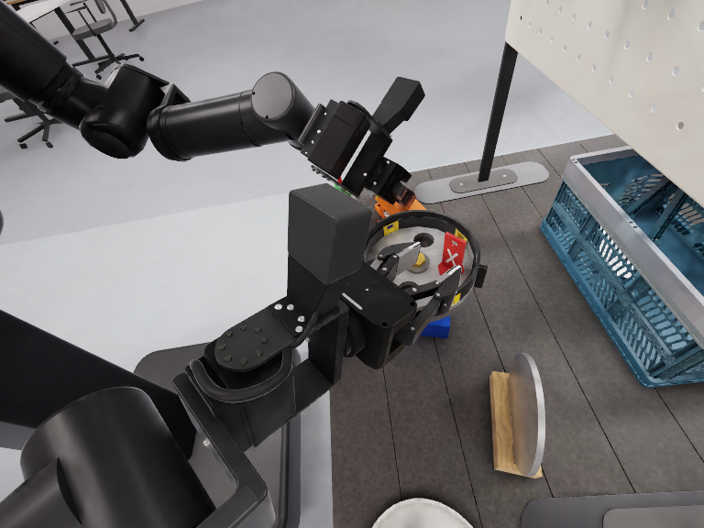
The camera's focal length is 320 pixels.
> Which is farther away in this picture, the spot at (633, 518) or the teal crate at (654, 326)?
teal crate at (654, 326)
> Is the disc at (523, 442) less than 200 millimeters away from where the picture was taken?
nope
> How much distance separates the camera from the spot at (113, 297)? Answer in mm.
1592
> What's the distance from my viewpoint to the spot at (455, 525)? Answer in mm.
353
> In this image, which is closer: the spot at (489, 137) or the spot at (22, 38)?
spot at (22, 38)
> How much further from the lens than the spot at (115, 126) is the spot at (61, 404)? Answer in mm.
133
> The disc at (523, 442) from the spot at (113, 297), distance? Answer in mm.
1888
